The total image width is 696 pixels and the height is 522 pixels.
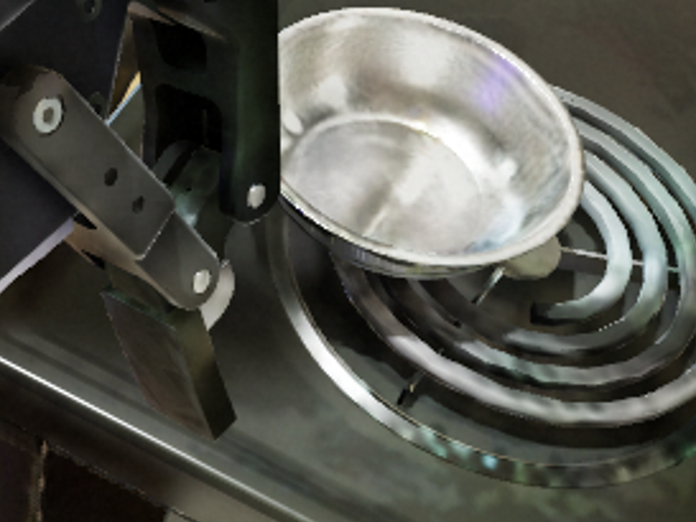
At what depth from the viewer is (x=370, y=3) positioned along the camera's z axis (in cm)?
51.2

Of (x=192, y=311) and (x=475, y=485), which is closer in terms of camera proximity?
(x=192, y=311)

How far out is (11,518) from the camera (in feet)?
1.423

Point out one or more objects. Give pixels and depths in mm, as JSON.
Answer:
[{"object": "steel bowl", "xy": [373, 148], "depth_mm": 436}]

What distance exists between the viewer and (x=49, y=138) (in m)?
0.173

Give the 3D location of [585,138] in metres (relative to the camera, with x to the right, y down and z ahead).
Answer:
(0.088, -0.045, 0.472)

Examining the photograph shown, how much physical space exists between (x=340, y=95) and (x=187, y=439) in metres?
0.150

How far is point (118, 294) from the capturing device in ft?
0.760

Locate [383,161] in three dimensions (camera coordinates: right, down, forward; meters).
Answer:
(0.012, -0.035, 0.433)

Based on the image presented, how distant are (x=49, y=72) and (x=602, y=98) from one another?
14.59 inches

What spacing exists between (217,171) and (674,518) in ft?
0.754

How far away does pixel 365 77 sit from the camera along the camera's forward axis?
17.59 inches

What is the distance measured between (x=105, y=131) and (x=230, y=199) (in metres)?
0.043

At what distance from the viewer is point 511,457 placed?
389mm

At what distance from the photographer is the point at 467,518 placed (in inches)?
14.62

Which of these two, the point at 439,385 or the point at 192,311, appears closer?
the point at 192,311

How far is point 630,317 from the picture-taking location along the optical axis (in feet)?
1.375
